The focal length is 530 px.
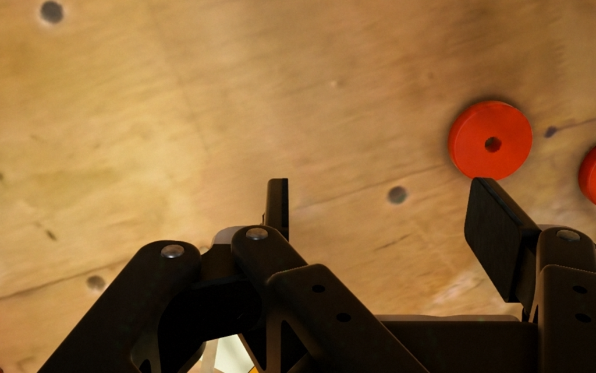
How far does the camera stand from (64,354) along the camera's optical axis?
85mm

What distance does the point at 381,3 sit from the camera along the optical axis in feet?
0.745

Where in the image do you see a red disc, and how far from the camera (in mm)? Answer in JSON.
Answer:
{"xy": [513, 142], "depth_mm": 243}

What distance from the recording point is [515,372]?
0.086 metres

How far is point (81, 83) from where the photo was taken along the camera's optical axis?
235mm

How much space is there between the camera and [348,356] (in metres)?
0.079

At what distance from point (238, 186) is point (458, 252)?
0.386 feet

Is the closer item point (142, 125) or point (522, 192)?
point (142, 125)

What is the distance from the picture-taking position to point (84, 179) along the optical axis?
25.1 cm

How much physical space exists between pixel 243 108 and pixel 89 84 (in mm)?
69

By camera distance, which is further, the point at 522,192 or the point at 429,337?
the point at 522,192

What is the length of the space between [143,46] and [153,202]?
73 millimetres

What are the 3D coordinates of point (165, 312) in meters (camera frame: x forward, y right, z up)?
(0.114, -0.029, -0.027)

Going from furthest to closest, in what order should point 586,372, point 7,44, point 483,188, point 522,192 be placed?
point 522,192, point 7,44, point 483,188, point 586,372

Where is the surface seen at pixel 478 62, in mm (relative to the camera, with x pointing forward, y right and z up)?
(238, 81, 56)

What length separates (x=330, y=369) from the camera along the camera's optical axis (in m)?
0.080

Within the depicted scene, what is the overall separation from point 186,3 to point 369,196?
0.121 m

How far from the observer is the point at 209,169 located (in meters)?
0.252
